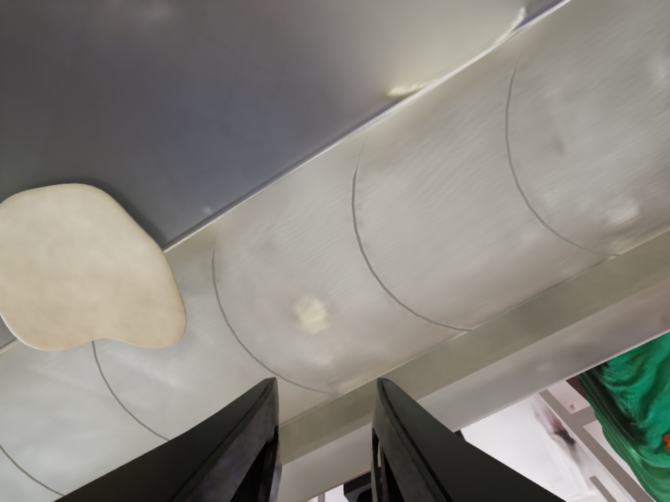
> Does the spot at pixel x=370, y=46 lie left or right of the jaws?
right
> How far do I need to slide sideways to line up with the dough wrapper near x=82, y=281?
13 cm to the left
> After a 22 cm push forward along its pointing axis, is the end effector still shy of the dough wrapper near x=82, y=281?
no
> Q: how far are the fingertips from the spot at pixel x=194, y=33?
roughly 17 cm
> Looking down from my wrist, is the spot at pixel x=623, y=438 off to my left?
no
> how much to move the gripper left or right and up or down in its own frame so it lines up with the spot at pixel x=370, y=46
2 cm to the right, 12 cm up
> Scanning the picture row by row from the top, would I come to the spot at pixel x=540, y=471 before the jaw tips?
no
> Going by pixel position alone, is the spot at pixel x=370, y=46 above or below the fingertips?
above
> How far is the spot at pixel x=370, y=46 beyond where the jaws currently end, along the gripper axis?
roughly 10 cm
